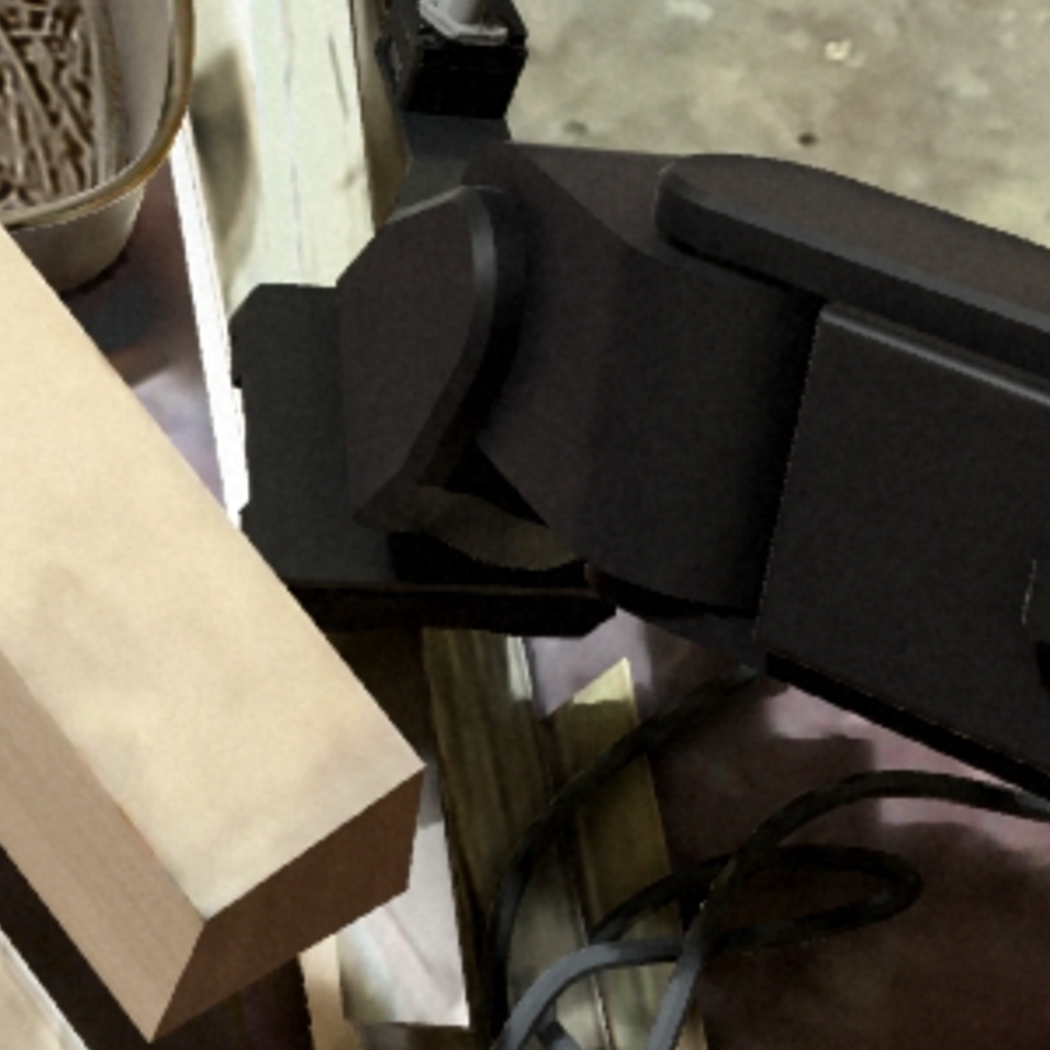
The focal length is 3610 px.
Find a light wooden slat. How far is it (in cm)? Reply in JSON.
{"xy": [302, 5], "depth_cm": 88.8}
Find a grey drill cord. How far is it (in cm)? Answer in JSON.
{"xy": [544, 988], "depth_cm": 83.7}
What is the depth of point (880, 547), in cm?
59.6
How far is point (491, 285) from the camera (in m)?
0.663
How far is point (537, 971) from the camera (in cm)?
87.9
